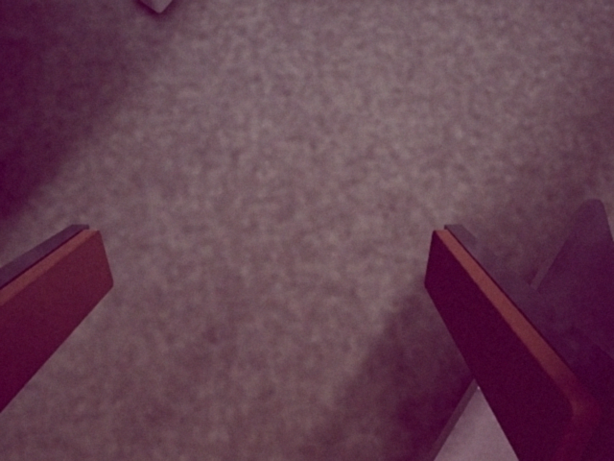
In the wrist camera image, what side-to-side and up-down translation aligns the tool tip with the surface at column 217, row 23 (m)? Correction is 0.097 meters to the left and 0.090 meters up.
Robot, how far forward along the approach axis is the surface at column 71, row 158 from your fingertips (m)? I'd say 0.317 meters.
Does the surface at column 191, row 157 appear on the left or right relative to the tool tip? It's left for the surface at column 191, row 157.
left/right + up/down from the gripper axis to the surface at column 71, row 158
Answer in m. In gripper coordinates, pointing the fingers straight at the surface at column 71, row 158 calls for a shift of 0.253 meters to the left and 0.050 meters down.
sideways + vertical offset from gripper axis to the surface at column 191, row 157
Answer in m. The in-plane displacement from the gripper axis to the surface at column 191, row 157 amounts to 0.121 meters to the left and 0.051 meters down.
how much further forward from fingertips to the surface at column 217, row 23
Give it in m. Looks like 0.411 meters.
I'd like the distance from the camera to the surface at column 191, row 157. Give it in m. I'd estimate 0.397 meters.
